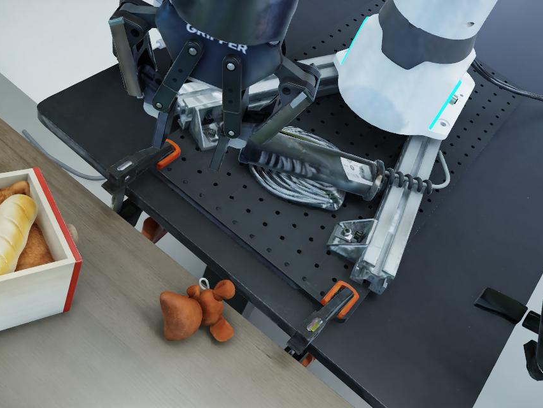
[request] please estimate depth for the open drawer at (36, 291)
Reply in plain English.
[reply] 55.2 centimeters or so.
[request] The orange plush toy at (184, 310) — depth? Reply in plain English.
[reply] 59.9 centimeters or so.
[request] i need the depth for pixel (149, 50)
Reply in plain English.
[reply] Estimated at 43.1 centimeters.
